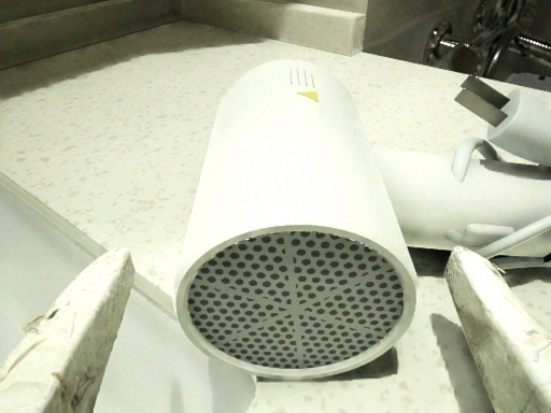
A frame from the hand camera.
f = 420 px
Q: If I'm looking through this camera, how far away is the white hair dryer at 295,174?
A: 11.5 cm
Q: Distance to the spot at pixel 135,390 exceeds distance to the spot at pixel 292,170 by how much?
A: 11.7 cm
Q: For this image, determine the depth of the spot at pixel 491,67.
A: 50.9 cm
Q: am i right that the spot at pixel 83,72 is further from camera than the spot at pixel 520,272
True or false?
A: True
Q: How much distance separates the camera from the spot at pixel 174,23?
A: 51.3 cm
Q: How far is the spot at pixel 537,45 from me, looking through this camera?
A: 55.3 cm
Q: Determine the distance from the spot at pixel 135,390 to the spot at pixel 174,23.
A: 43.1 cm
